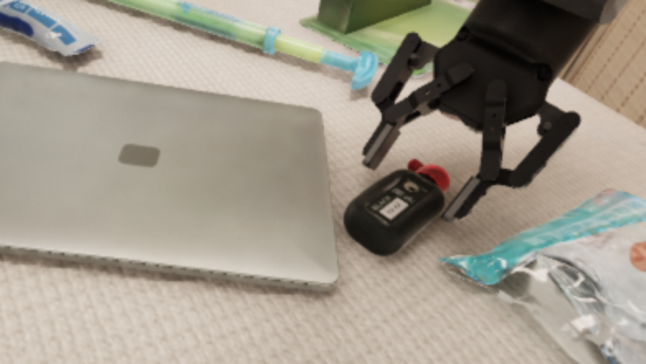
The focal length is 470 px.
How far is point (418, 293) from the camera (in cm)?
32.1
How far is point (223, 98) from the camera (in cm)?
43.6
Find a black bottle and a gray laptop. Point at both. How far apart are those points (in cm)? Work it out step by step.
Black bottle: pixel (405, 192), depth ≈ 35.3 cm
Gray laptop: pixel (101, 189), depth ≈ 32.6 cm
Offset across the image ≈ 22.0 cm
Depth offset = 35.3 - 32.6 = 2.7 cm
Distance = √(offset across the image² + depth offset²) = √(22.0² + 2.7²) = 22.2 cm
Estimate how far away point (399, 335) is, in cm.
29.4
